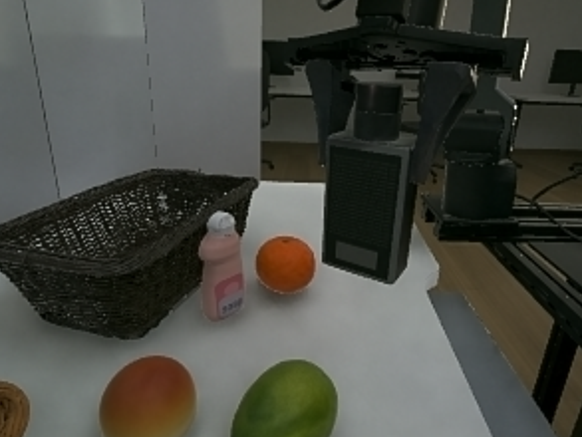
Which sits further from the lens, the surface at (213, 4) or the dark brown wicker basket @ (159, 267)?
surface at (213, 4)
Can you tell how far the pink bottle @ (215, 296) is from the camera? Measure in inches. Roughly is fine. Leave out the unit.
16
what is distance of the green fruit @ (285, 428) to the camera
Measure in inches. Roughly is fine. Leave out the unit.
10
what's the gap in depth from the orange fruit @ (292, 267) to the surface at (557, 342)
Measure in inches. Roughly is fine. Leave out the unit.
7
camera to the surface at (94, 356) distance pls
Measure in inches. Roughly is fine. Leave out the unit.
15
